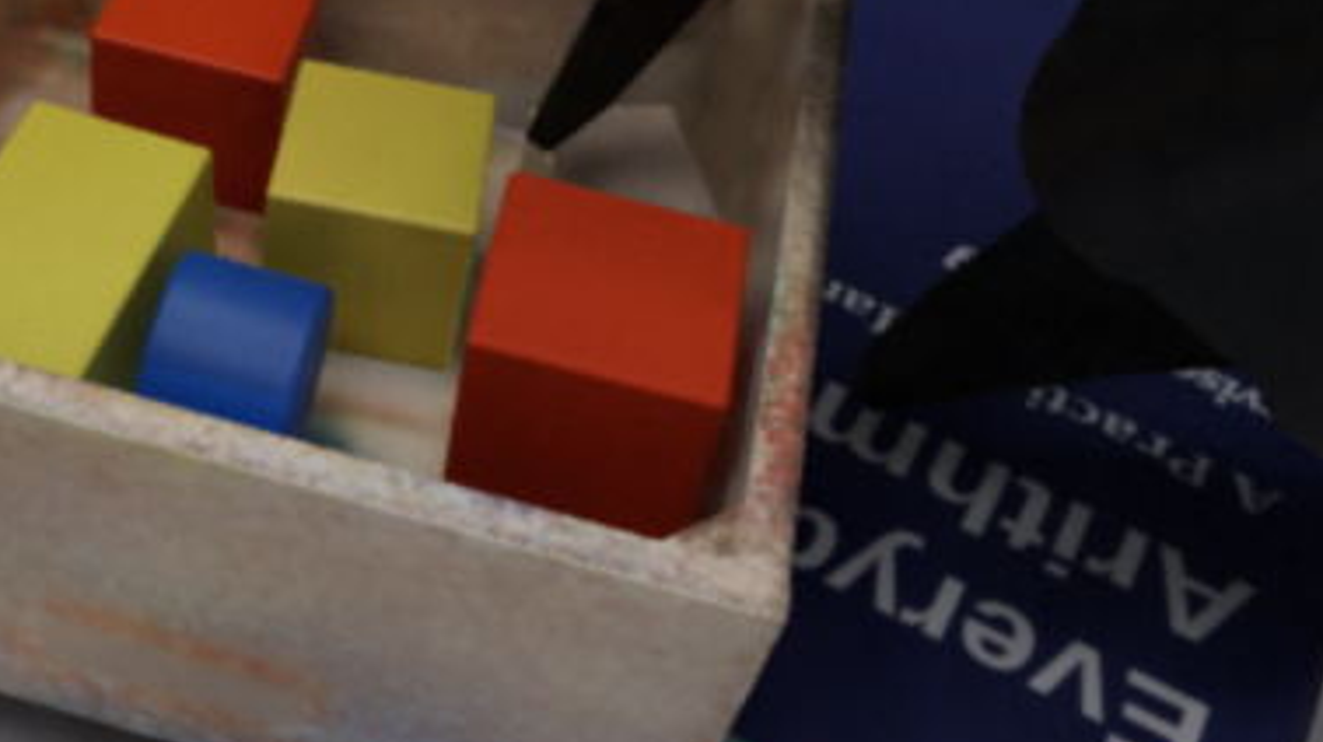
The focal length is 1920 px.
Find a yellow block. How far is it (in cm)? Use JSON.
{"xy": [407, 162], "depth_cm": 26.8}
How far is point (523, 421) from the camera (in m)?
0.216
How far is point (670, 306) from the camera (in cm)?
21.5
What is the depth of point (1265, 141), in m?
0.137
